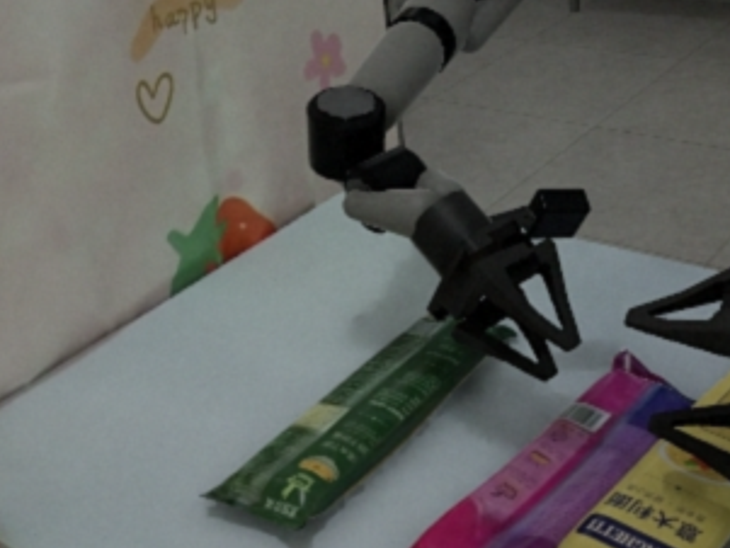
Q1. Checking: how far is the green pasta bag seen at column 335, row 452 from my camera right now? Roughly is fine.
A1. 0.84 m

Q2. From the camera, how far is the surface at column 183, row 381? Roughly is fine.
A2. 1.00 m

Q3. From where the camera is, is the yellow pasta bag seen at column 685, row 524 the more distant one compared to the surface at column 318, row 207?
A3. no

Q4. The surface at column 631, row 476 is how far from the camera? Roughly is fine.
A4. 0.77 m

